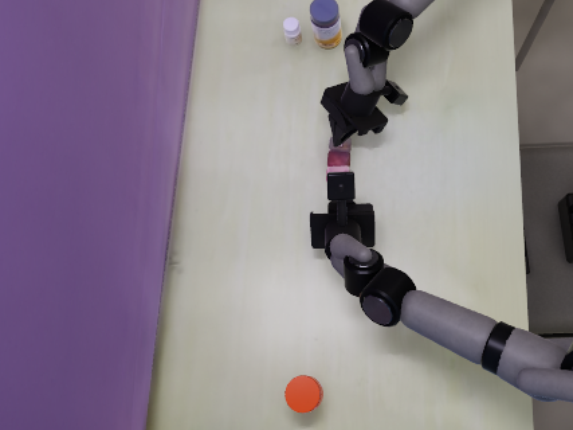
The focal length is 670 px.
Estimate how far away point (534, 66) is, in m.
2.050
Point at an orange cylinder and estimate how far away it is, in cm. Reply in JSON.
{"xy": [305, 401], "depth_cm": 98.2}
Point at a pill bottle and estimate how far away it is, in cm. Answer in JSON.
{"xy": [330, 32], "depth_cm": 122.6}
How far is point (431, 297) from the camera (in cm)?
89.4
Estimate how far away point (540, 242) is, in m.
1.672
